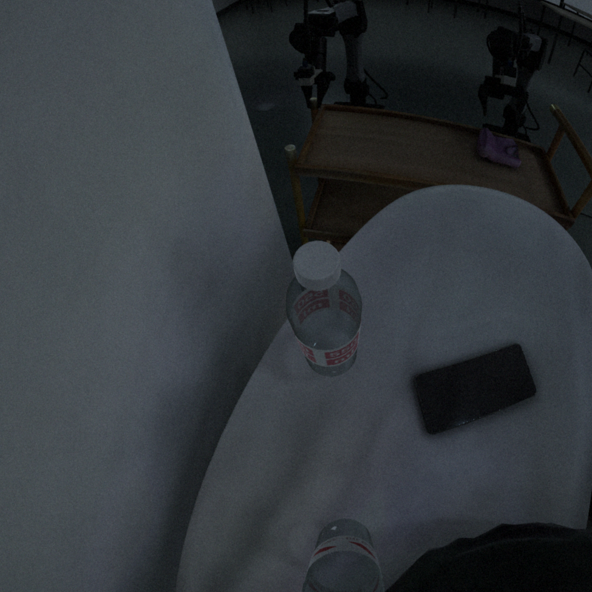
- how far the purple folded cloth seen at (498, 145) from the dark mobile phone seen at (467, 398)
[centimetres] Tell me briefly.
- Looks like 64.3 cm.
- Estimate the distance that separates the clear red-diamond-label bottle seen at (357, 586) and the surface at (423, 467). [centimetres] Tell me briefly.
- Around 20.1 cm, point to point.
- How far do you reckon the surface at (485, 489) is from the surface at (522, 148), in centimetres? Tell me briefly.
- That's roughly 83.2 cm.
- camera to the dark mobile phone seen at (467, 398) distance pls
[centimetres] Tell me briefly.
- Roughly 32.1 cm.
